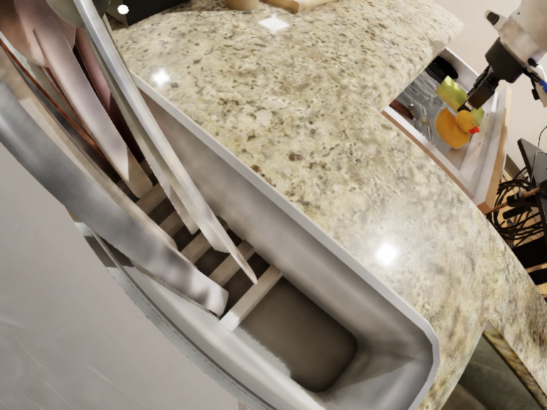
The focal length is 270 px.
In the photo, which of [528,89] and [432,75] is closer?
[432,75]

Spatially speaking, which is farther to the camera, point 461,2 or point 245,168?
point 461,2

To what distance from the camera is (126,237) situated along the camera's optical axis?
2.16 inches

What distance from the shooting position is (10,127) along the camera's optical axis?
0.026 metres

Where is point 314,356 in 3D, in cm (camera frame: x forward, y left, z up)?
(10.3, -1.8, -6.6)

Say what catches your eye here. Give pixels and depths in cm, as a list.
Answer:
- pinkish flat utensil (45, 38): 5.3 cm
- curved grey strip (163, 267): 6.8 cm
- yellow duck toy (444, 122): 38.8 cm
- sponge (454, 92): 42.4 cm

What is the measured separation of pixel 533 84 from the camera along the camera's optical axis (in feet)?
0.963

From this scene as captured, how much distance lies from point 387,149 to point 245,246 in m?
0.157

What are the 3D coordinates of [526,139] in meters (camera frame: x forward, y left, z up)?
(1.225, -1.744, 0.454)

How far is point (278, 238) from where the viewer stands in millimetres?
90

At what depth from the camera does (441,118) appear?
391 millimetres

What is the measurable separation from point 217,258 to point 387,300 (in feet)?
0.241

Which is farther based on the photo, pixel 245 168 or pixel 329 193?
pixel 329 193

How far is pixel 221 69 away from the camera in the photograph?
21.9 cm

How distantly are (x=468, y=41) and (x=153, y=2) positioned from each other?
1.846 metres

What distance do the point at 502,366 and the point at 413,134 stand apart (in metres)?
0.311

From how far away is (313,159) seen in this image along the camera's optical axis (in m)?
0.193

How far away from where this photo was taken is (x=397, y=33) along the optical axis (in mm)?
309
